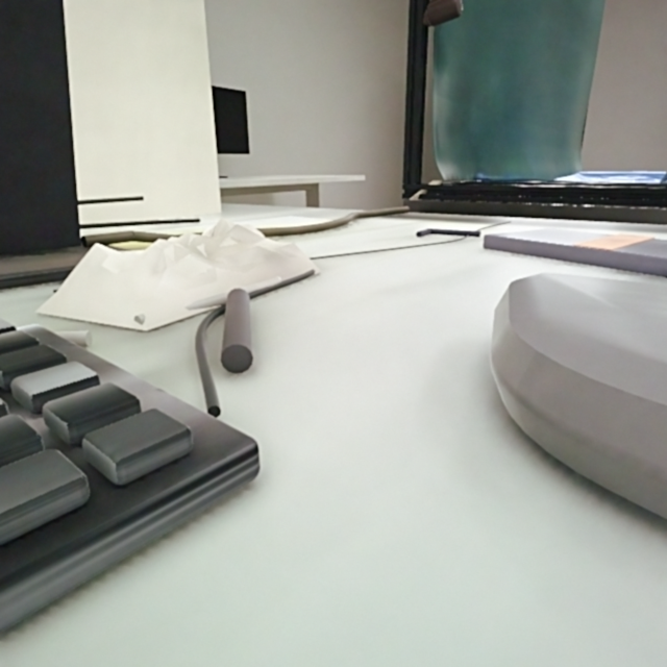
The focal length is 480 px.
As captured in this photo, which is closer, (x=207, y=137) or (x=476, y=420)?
(x=476, y=420)

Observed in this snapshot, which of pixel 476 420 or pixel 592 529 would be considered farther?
pixel 476 420

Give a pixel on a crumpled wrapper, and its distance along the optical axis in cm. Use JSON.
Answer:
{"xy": [197, 267], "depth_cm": 22.0}

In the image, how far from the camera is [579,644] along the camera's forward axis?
65mm

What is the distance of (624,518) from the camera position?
0.289 feet

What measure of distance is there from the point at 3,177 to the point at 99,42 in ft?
1.03

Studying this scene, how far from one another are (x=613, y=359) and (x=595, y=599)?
42 millimetres

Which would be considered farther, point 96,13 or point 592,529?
point 96,13

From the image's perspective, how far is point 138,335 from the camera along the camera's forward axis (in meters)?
0.19

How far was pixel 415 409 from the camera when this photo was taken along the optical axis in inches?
5.06

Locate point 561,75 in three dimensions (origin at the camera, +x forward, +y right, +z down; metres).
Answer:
(1.188, 0.559, -0.633)

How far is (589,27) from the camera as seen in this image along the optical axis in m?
1.33

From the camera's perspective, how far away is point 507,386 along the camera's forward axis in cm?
10.9

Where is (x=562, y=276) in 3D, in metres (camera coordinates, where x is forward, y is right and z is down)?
(0.152, 0.072, -0.018)

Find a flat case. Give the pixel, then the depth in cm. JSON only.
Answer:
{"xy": [636, 251], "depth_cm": 28.7}

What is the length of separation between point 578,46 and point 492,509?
1547 millimetres

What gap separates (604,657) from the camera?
0.208 ft

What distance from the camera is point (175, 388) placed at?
14.2 cm

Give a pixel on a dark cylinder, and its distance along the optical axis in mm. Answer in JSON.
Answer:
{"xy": [231, 359], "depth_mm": 148}
